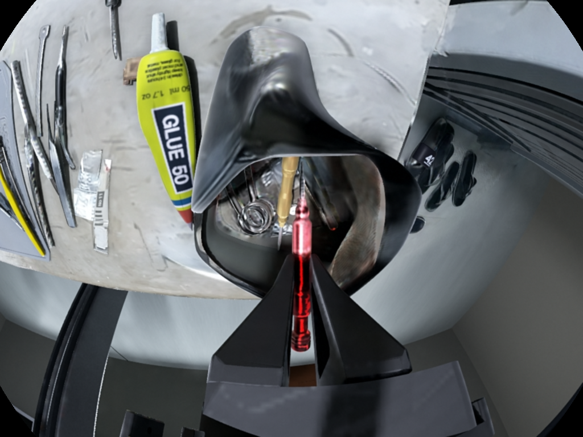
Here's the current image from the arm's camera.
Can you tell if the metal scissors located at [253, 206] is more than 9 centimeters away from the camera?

yes

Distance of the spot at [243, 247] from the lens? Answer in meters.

The camera is 0.192 meters from the spot at [243, 247].

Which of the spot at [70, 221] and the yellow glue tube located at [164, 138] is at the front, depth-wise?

I'd say the yellow glue tube located at [164, 138].

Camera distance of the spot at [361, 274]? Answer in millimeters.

Approximately 129 millimeters.

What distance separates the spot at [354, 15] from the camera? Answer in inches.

Roughly 4.4 inches.

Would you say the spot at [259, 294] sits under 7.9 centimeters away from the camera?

no

